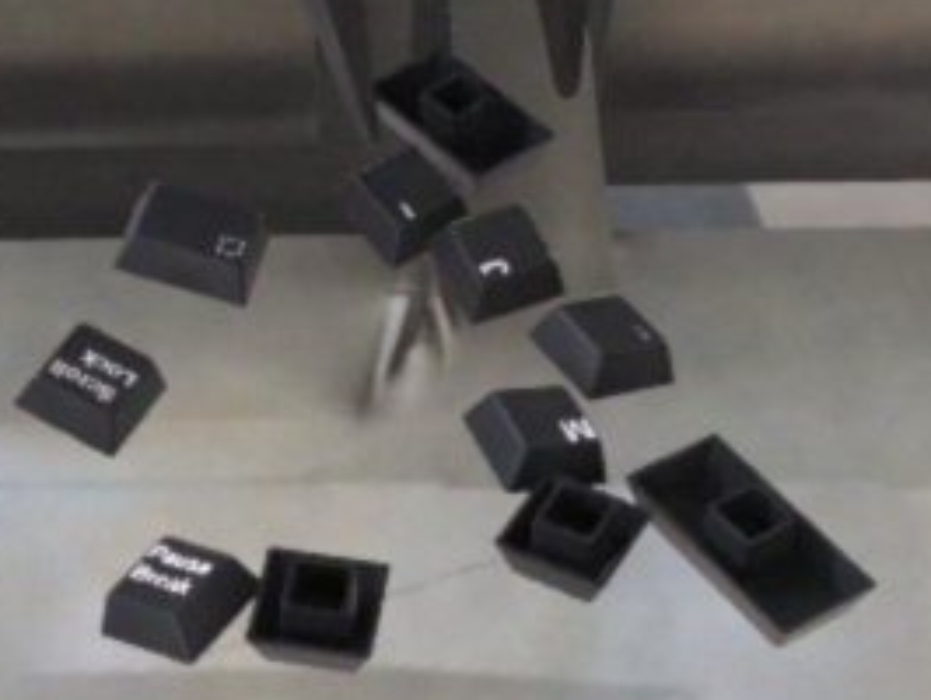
Measure the width of the small black keycap at pixel <316, 603> from the image. Give it in centimetres. No need to be exact. Just the number.
Answer: 2
Depth to the black keycap at pixel <610, 365>, please. Give it in centimetres. No need to be exact. Just the number.
Answer: 35
Test: the black keycap at pixel <610, 365> width greater than 4 cm?
Answer: no
the black pause keycap at pixel <155, 600> how wide
Give it in centimetres. No need to be exact. Just the number.
Answer: 2
